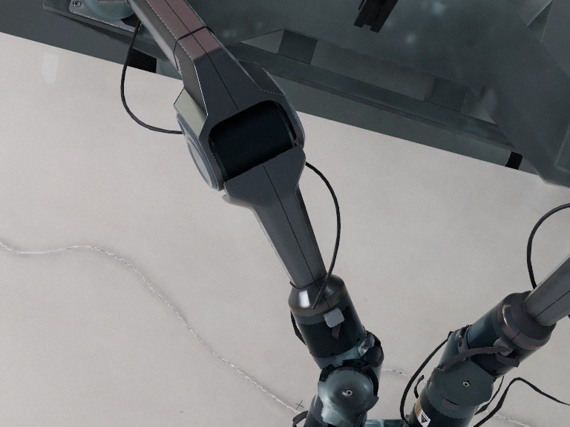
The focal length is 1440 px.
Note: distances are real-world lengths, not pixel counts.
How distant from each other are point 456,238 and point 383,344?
14.7 centimetres

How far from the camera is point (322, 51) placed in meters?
2.086

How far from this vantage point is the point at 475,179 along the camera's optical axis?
1.635m

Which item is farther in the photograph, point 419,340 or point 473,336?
point 419,340

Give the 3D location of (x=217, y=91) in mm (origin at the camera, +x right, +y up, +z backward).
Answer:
(-60, 109, -1285)

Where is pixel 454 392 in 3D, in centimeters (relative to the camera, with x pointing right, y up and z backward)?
(16.4, -17.3, -138.6)

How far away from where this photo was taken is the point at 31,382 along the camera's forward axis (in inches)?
60.97

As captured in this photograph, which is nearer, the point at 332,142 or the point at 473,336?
the point at 473,336

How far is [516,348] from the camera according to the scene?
4.350 ft

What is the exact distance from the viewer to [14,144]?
1.586 metres

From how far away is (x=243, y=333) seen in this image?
158.0 cm

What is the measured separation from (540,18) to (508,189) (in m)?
0.572

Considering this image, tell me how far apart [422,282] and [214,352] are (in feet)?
0.810

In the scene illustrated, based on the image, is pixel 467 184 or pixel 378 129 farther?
pixel 378 129

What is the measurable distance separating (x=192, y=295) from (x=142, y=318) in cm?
6.1

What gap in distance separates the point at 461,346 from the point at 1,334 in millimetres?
509

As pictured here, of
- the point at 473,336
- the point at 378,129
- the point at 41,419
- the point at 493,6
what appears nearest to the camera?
the point at 473,336

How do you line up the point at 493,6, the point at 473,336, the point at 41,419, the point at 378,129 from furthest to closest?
the point at 378,129 → the point at 493,6 → the point at 41,419 → the point at 473,336

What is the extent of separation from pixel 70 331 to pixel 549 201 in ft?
1.836

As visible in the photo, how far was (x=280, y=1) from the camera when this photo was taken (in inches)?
63.94

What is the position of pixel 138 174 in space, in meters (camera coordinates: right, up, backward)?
(-0.163, 0.043, -1.595)

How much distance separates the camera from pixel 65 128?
1.595m

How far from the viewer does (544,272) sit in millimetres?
1627
